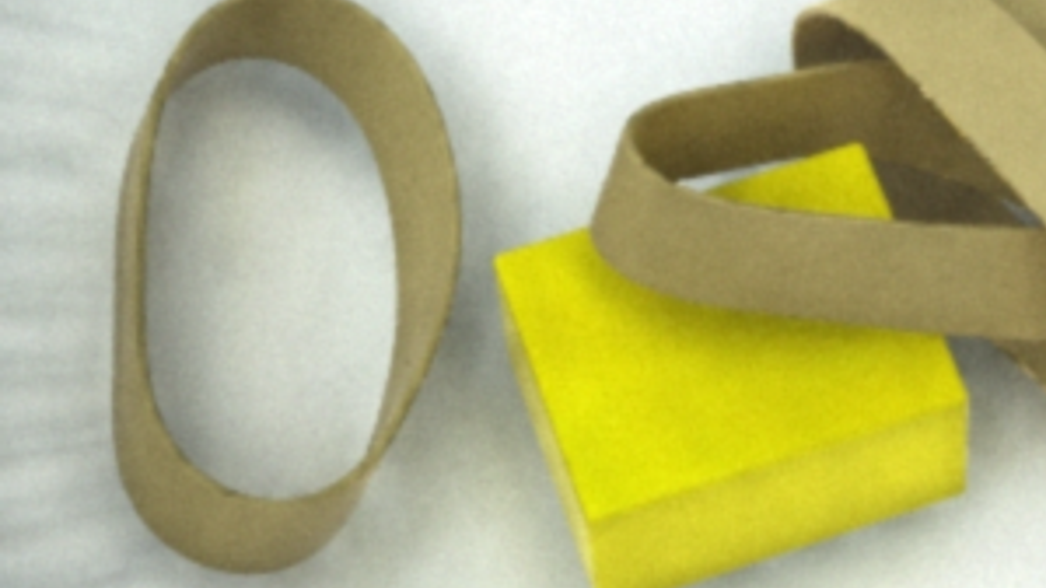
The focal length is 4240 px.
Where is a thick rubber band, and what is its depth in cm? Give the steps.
Position in the image: (327, 54)
Edges: (115, 271), (458, 286)
Apparent size = √((458 - 115)² + (286 - 271)²) = 343 px
Physical size ≈ 2.8 cm
Depth = focal length · physical size / apparent size = 4240 · 2.8 / 343 = 34.6 cm
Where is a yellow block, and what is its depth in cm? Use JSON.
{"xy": [652, 404], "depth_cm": 33.9}
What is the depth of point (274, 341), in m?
0.358
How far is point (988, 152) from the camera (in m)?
0.343
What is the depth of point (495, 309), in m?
0.364
